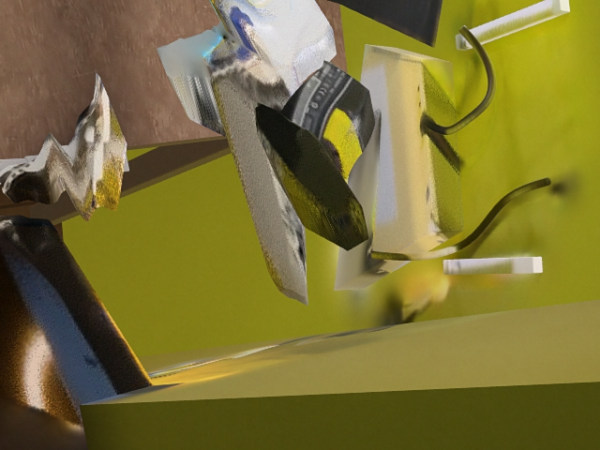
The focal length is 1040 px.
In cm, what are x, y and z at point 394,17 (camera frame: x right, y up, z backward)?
(8.1, 17.8, -89.6)

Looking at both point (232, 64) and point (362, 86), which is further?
point (362, 86)

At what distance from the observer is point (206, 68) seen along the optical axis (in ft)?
2.790

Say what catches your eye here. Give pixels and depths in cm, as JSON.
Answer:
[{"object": "dark elongated slab", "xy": [285, 144], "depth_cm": 85.8}]

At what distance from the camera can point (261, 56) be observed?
2.897 ft

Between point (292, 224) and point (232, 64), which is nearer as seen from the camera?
point (232, 64)

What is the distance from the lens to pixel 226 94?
0.860 meters

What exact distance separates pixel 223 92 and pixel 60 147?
139 mm

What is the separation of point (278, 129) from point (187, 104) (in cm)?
7.8

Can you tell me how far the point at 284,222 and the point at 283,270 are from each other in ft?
0.139

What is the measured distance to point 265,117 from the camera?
2.791ft

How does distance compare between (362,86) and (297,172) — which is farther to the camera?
(362,86)

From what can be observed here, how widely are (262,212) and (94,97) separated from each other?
0.173 metres

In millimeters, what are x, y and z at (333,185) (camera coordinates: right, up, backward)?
(28, 34, -880)

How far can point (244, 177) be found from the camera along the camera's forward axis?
0.886 metres

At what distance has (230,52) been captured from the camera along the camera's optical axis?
866 millimetres

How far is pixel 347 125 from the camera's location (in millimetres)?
902

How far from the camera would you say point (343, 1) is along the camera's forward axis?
36.60 inches
